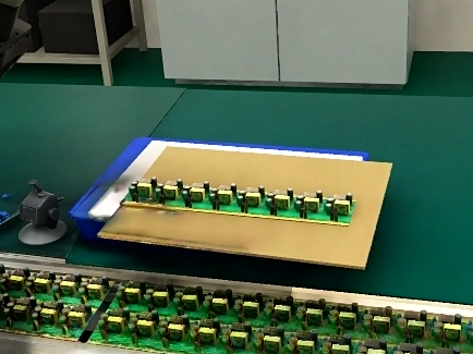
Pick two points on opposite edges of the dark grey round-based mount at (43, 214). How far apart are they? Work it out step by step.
Actual size ~ 5.9 cm
Edge pixels: (42, 245), (44, 191)
Apparent size = sqrt((44 - 42)**2 + (245 - 191)**2) = 54 px
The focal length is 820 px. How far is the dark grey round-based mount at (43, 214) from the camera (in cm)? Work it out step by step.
Depth = focal length * actual size / apparent size = 820 * 5.9 / 54 = 89.6 cm
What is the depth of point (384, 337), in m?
0.74
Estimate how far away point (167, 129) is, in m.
1.16
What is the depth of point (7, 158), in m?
1.12
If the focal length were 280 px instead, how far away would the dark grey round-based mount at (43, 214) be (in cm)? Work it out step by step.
Depth = focal length * actual size / apparent size = 280 * 5.9 / 54 = 30.6 cm
